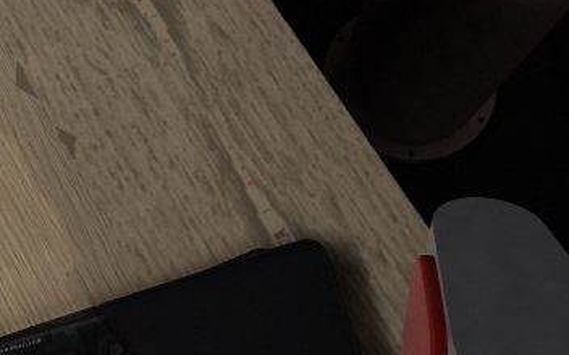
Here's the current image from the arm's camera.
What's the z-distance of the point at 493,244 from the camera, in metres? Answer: 0.144 metres
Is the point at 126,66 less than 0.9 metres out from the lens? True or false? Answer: true
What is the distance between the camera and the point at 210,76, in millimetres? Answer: 391 millimetres
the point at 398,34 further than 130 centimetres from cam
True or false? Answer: false
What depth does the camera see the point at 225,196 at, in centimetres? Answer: 37.4 centimetres
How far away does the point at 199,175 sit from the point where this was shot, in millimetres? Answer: 376 millimetres
